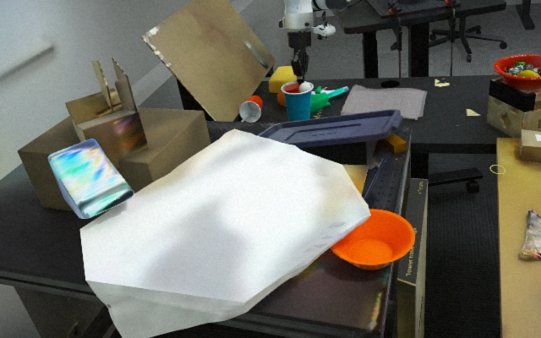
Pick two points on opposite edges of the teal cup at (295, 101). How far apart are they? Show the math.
True span ≈ 7.9 cm
Edges: (285, 101), (310, 101)
Span in the image = 310 − 285 = 25 px
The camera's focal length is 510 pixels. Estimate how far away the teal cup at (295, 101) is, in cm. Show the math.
Depth = focal length × true span ÷ span in the image = 510 × 7.9 ÷ 25 = 161.2 cm
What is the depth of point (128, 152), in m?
1.12
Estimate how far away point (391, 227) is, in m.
1.01
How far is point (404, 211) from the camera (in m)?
1.51
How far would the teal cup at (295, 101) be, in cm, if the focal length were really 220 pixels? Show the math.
Depth = focal length × true span ÷ span in the image = 220 × 7.9 ÷ 25 = 69.5 cm
